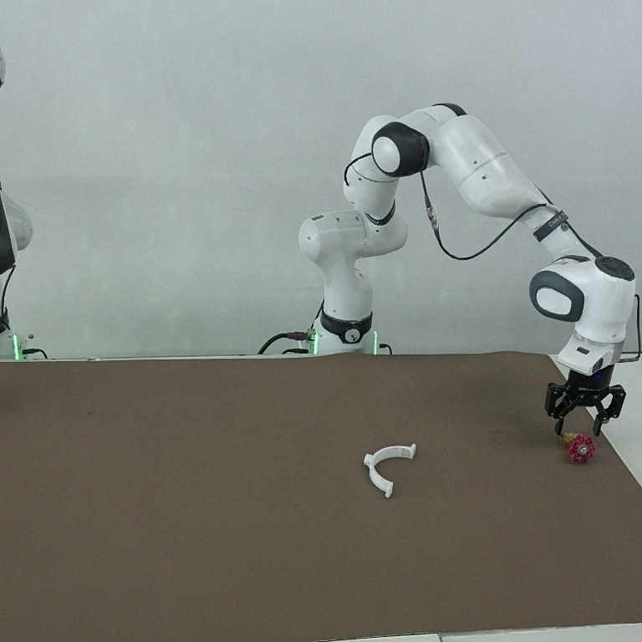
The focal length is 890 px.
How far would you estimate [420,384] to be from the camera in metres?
1.880

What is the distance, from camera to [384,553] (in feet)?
4.605

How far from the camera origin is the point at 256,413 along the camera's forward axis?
1740 millimetres

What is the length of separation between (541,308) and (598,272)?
126mm

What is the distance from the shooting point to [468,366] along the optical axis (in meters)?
1.965

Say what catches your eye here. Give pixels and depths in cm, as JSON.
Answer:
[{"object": "brass valve", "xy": [583, 449], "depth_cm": 164.8}, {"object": "white curved bracket", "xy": [388, 486], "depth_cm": 152.0}]

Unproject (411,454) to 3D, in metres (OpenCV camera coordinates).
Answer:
(0.165, 0.242, 1.625)

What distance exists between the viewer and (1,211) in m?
1.627

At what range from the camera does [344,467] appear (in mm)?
1594

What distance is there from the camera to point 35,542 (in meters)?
1.382

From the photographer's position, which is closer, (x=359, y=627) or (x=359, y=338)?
(x=359, y=627)

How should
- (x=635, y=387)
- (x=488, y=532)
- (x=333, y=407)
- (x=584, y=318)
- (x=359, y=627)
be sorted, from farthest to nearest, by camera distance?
(x=635, y=387) > (x=333, y=407) > (x=584, y=318) > (x=488, y=532) > (x=359, y=627)

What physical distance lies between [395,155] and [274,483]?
24.91 inches

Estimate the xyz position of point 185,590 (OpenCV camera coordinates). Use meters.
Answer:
(-0.199, 0.395, 1.311)

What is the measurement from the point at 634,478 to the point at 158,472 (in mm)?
862

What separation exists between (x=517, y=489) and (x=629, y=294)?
0.389 meters

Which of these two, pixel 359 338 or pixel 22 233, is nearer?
pixel 22 233

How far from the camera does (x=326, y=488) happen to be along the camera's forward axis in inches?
60.60
